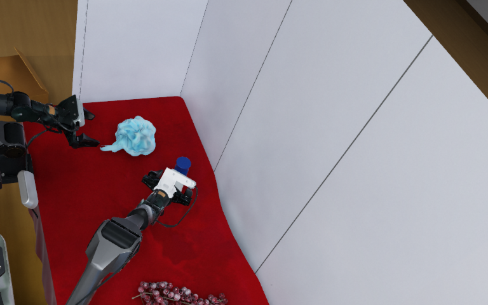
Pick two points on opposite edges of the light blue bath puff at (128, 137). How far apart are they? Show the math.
True size: about 11.9 cm
Edges: (126, 152), (132, 118)
Size in pixels = sqrt((132 - 126)^2 + (152 - 118)^2) = 35 px
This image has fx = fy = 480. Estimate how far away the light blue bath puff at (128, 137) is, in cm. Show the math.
Depth = focal length * true size / size in pixels = 480 * 11.9 / 35 = 163.2 cm
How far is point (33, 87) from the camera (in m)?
2.36
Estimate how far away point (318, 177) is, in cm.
124.0
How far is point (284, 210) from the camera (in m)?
1.40
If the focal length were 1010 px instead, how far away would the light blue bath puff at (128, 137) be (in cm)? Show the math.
Depth = focal length * true size / size in pixels = 1010 * 11.9 / 35 = 343.4 cm
